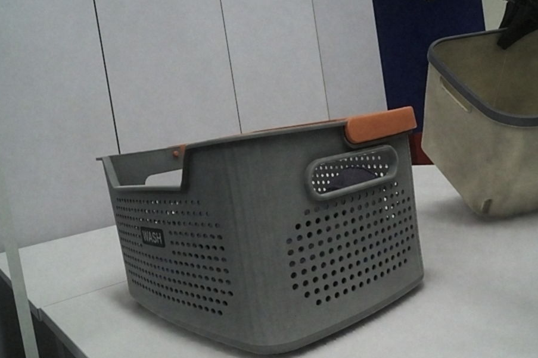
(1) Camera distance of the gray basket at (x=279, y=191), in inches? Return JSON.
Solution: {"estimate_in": 16.4}
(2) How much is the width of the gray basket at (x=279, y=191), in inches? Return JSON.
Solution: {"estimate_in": 7.5}
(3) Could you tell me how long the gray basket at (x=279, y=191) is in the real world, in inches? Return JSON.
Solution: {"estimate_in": 13.8}
